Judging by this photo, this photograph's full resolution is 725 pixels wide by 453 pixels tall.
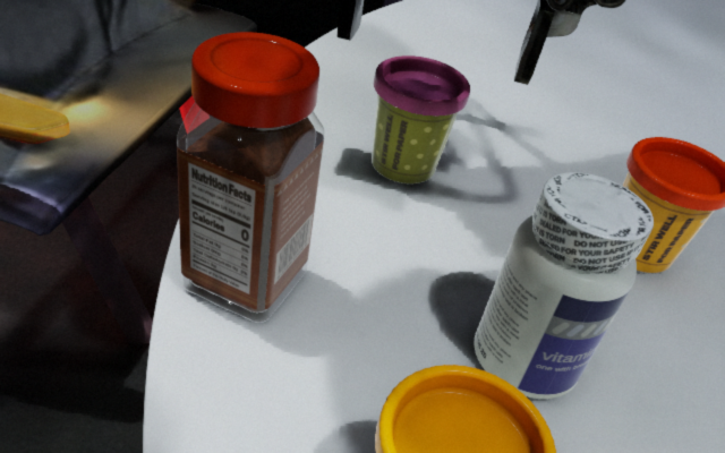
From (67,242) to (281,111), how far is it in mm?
1229

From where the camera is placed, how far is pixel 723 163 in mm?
331

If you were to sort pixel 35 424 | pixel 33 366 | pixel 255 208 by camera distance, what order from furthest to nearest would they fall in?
pixel 33 366, pixel 35 424, pixel 255 208

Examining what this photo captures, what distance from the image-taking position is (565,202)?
23.6cm

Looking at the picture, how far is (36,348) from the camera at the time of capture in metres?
1.120

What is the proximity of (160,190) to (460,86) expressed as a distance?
1.234 metres

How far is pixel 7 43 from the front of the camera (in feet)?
3.525

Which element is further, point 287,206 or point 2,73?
point 2,73

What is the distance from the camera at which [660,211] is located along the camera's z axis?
0.319 m

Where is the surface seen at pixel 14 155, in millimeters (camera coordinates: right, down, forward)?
(-449, -91, 865)

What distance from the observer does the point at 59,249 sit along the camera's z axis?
1302 mm

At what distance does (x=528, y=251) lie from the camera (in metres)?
0.244

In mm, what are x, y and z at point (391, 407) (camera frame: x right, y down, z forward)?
(8, 52, 192)

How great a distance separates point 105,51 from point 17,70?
147 millimetres

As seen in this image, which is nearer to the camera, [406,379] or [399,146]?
[406,379]

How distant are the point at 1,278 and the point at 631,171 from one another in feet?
3.945

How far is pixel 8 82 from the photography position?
1.014 meters
